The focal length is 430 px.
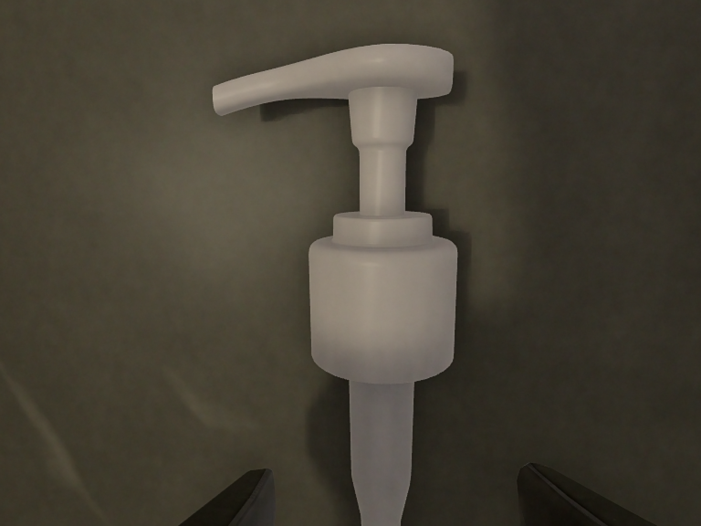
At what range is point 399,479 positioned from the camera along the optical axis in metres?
0.09

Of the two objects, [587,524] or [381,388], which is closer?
[587,524]

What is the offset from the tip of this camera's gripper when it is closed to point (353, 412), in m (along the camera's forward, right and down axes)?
(0.001, -0.009, -0.015)

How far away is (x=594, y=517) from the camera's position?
0.06 m

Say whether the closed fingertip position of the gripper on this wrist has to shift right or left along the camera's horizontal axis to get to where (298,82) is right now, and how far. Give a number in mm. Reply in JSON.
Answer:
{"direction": "left", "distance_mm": 18}

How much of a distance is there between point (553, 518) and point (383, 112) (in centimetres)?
7.2

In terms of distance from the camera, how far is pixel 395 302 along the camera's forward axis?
0.07 m

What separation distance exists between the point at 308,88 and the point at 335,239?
2.7cm

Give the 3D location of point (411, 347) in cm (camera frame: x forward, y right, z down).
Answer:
(7.3, 1.0, 1.4)

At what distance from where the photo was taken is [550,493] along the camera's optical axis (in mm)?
71

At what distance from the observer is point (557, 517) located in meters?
0.07

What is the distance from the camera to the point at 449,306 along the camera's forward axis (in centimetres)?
7.8

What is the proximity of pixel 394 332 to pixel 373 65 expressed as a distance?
0.04m

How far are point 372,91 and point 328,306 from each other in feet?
0.12

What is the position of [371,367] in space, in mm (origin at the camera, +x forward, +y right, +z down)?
(74, 3, 18)

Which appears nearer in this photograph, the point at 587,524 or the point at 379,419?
the point at 587,524

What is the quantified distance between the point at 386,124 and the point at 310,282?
31 mm

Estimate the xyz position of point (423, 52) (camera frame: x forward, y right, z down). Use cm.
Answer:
(6.7, 1.1, -3.3)

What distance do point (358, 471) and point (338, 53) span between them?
7.9 cm

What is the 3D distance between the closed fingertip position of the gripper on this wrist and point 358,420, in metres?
0.02

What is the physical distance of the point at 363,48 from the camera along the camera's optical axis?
6.7cm

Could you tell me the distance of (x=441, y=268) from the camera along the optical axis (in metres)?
0.07

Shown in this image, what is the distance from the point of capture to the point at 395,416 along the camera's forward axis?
0.275 feet
